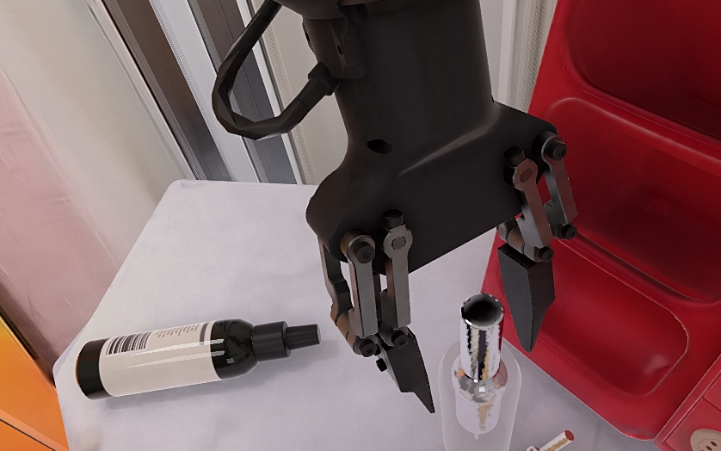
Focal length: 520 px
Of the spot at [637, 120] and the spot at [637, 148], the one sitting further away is the spot at [637, 148].
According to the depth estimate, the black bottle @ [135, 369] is 341 millimeters from the camera.
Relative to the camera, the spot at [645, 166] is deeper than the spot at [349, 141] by 195 millimeters.
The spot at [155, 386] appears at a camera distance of 347 millimeters.
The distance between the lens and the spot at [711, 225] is 358 millimeters.
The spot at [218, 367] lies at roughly 340 millimeters from the camera.
